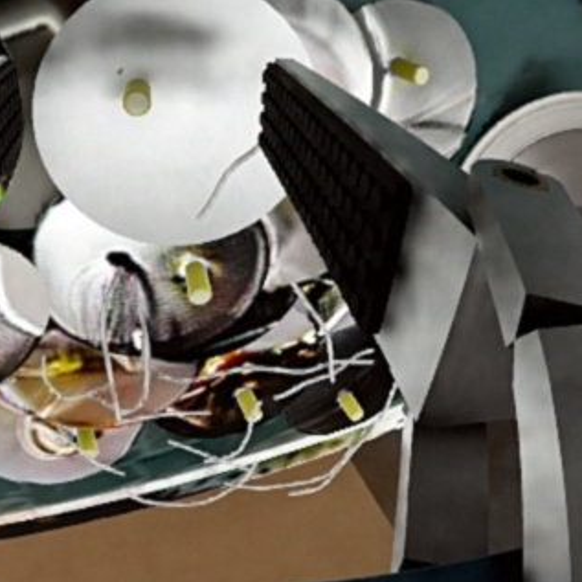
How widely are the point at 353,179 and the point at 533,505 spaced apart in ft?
0.179

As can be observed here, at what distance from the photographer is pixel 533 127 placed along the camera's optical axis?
9.03 inches

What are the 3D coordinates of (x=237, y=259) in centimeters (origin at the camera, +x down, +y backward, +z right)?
(-1.0, -18.9, -1.7)

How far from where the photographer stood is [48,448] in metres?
0.225

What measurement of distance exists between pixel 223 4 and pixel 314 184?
0.242 feet

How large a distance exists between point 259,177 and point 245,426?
0.458 ft

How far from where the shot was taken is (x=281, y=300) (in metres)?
0.222

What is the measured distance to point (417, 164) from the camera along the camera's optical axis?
6.8 centimetres

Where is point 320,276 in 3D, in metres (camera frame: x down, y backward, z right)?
(-0.005, -0.212, 0.011)

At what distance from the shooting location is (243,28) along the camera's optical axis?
0.464ft

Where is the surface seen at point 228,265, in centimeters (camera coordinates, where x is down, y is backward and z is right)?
(-0.8, -18.9, -2.0)

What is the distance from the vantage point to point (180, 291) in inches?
7.53

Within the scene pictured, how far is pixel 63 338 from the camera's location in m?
0.194

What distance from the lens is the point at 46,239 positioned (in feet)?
0.541

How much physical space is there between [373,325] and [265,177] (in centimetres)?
10.2

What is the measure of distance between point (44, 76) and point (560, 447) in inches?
5.85

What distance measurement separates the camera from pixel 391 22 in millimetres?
184
